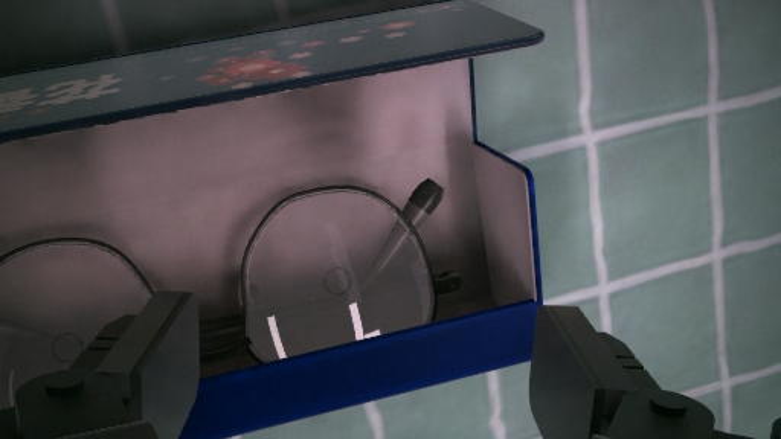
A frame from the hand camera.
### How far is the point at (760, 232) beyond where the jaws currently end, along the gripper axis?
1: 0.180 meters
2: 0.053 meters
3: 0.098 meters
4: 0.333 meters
3

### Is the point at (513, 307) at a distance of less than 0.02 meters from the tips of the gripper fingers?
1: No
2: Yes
1

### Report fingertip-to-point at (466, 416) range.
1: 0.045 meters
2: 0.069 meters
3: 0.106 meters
3

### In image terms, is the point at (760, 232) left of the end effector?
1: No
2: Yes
1

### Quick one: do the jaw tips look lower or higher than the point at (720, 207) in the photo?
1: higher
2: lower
2

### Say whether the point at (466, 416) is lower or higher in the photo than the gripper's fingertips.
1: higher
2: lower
2

